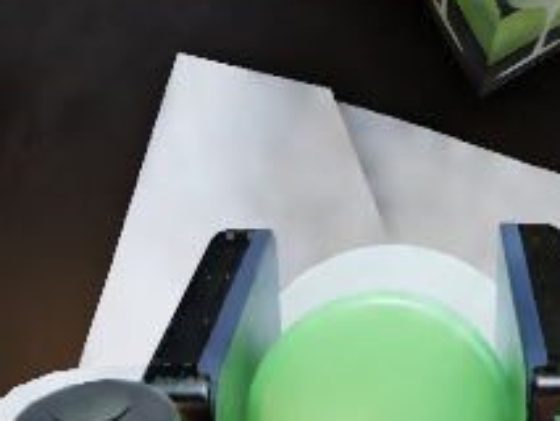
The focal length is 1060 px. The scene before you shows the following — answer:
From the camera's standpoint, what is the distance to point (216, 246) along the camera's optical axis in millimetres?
112

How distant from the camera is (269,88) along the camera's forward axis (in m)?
0.287

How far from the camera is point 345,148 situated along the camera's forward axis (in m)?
0.280

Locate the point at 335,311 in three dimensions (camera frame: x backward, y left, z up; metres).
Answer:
(-0.098, -0.005, -0.009)

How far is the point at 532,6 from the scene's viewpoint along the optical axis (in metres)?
0.230

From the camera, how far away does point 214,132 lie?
0.291m

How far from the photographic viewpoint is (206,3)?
0.306 meters

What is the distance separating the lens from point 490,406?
3.74 inches

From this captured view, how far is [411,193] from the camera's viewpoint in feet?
0.950

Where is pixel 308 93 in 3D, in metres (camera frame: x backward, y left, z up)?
(-0.282, -0.008, 0.031)

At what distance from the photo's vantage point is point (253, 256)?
0.108 m
